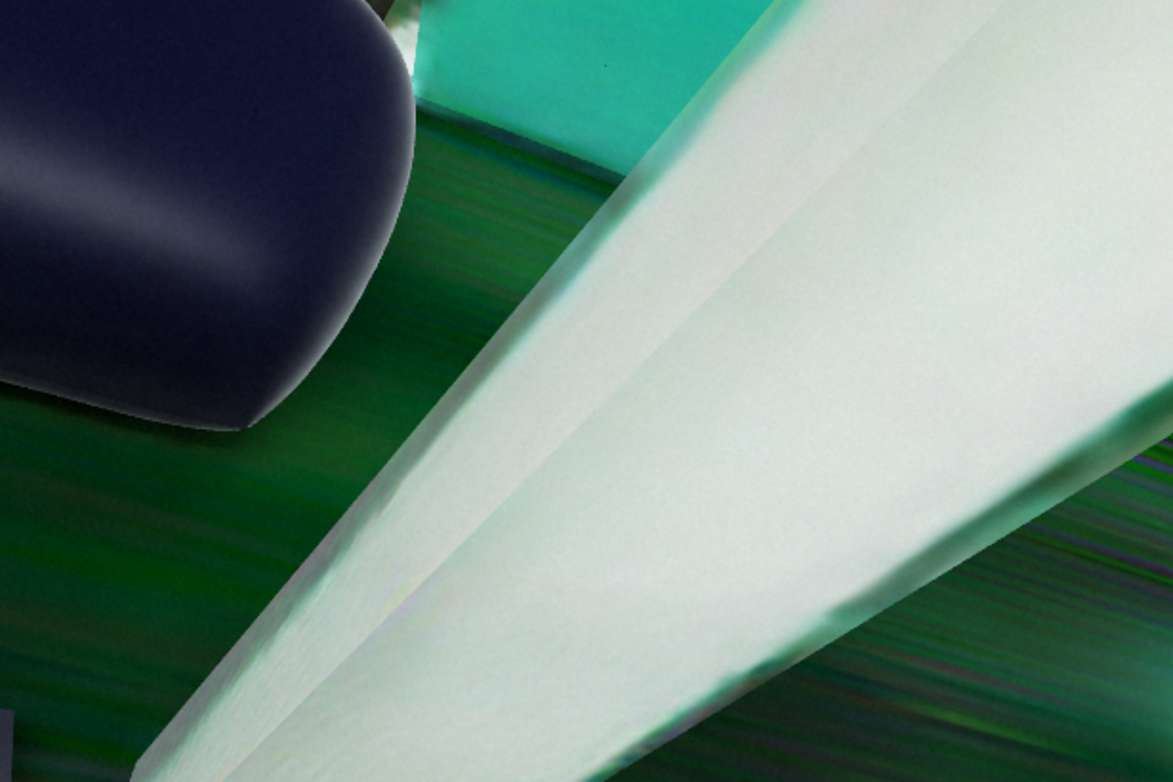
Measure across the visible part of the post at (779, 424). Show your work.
Actual size ≈ 7.3 cm
Edges: (568, 247), (951, 568)
Size in the image = √((951 - 568)² + (568 - 247)²) = 500 px
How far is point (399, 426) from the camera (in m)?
0.56
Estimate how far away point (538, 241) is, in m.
0.64
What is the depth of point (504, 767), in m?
0.27
